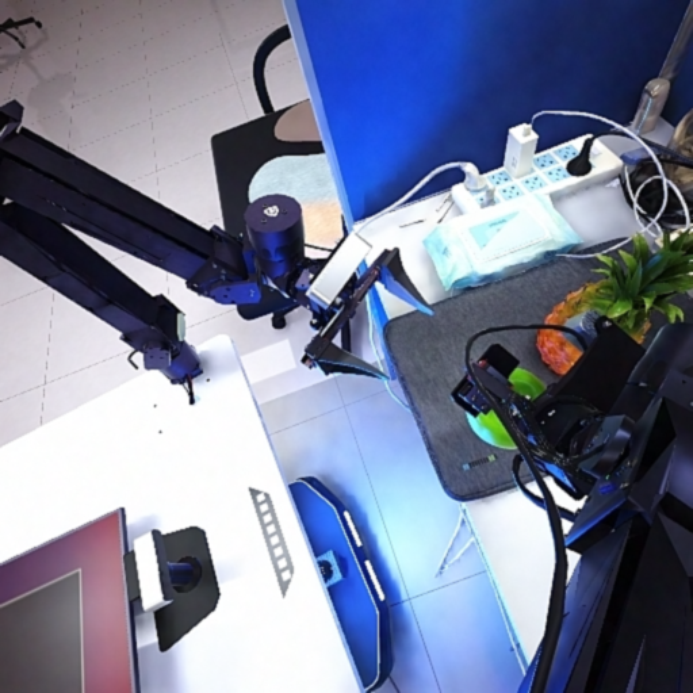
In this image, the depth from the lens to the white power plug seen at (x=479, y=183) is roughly 70.6 centimetres.
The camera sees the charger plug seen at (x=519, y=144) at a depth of 65.9 centimetres.
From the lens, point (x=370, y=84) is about 57.9 centimetres away.
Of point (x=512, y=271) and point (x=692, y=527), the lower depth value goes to point (x=692, y=527).
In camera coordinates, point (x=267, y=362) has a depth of 156.2 centimetres.
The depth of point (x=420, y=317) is 61.7 centimetres.
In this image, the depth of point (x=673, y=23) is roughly 62.1 centimetres.
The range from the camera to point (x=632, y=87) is 69.5 centimetres.
